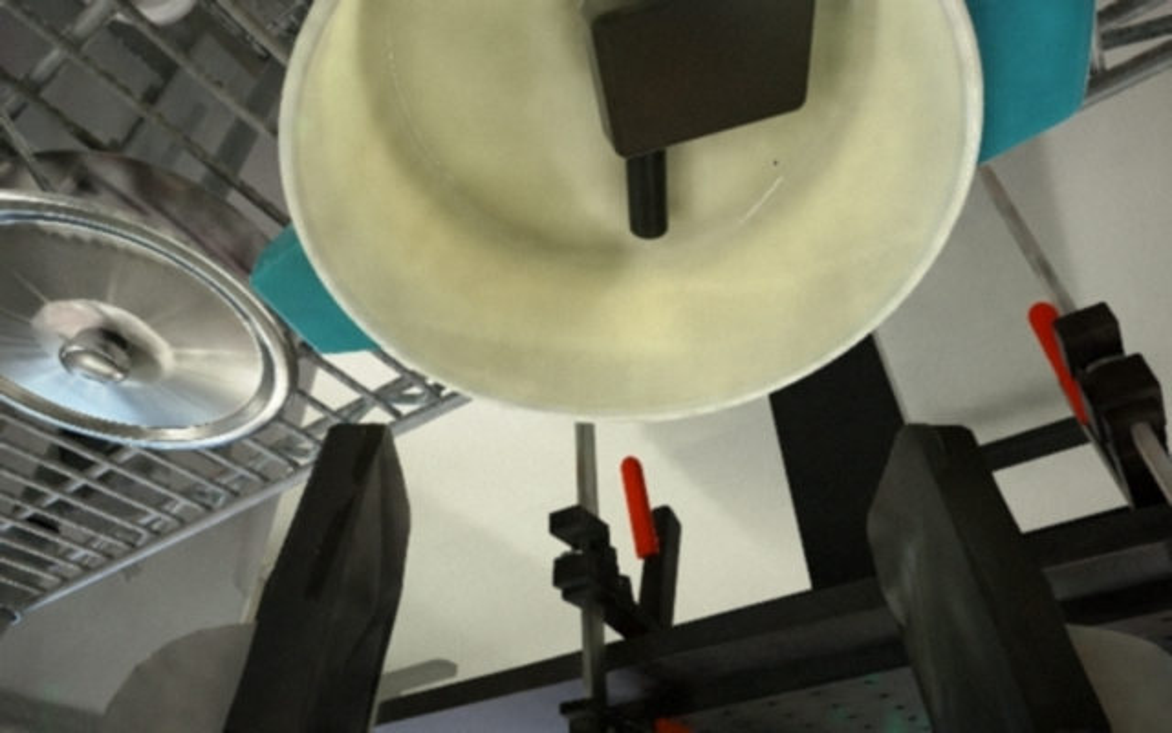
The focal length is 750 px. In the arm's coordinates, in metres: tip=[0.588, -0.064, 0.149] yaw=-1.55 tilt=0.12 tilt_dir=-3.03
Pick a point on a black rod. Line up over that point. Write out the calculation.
Black rod: at (641, 167)
Spot straight below the gripper: (616, 113)
Error right in the image ≈ 0.007 m
Error up in the image ≈ -0.024 m
Image right, in the arm's axes = (cos(yaw), sin(yaw)) = (cos(-1.55), sin(-1.55)) = (0.021, -1.000)
Image up, in the arm's axes = (-sin(yaw), cos(yaw)) = (1.000, 0.021)
Move = error right * image right + error up * image up = 0.007 * (0.021, -1.000) + (-0.024) * (1.000, 0.021) = (-0.024, -0.008) m
Target = tip + move = (0.588, -0.064) + (-0.024, -0.008) = (0.564, -0.072) m
Length of the move = sqrt((-0.024)^2 + (-0.008)^2) = 0.025 m
Lined up before moving (within 0.02 m)? 0.025 >= 0.02, so no
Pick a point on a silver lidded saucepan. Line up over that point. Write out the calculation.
Silver lidded saucepan: at (217, 372)
Spot straight below the gripper: (616, 113)
Error right in the image ≈ -0.112 m
Error up in the image ≈ -0.081 m
Image right, in the arm's axes = (cos(yaw), sin(yaw)) = (cos(-1.55), sin(-1.55)) = (0.021, -1.000)
Image up, in the arm's axes = (-sin(yaw), cos(yaw)) = (1.000, 0.021)
Move = error right * image right + error up * image up = -0.112 * (0.021, -1.000) + (-0.081) * (1.000, 0.021) = (-0.083, 0.110) m
Target = tip + move = (0.588, -0.064) + (-0.083, 0.110) = (0.505, 0.046) m
Length of the move = sqrt((-0.083)^2 + 0.110^2) = 0.138 m
Lined up before moving (within 0.02 m)? 0.138 >= 0.02, so no
